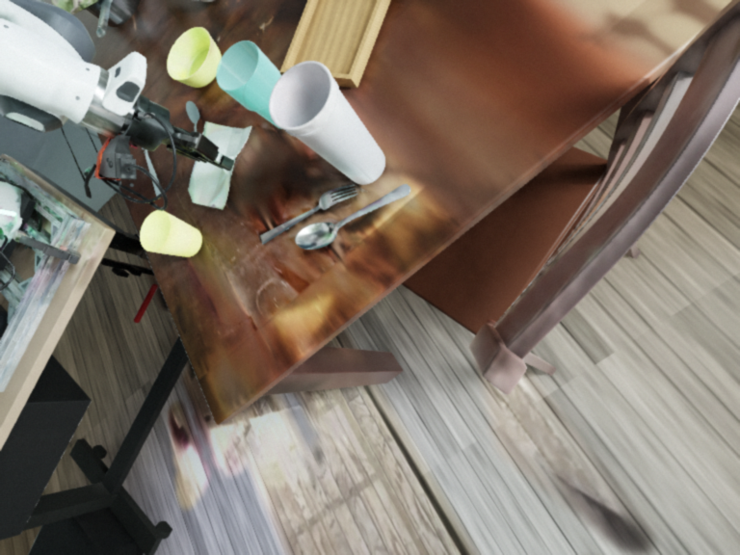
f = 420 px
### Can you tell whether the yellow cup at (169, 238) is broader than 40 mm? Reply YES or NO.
YES.

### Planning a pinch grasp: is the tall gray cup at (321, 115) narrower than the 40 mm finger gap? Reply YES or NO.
NO.

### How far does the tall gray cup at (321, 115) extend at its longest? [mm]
197

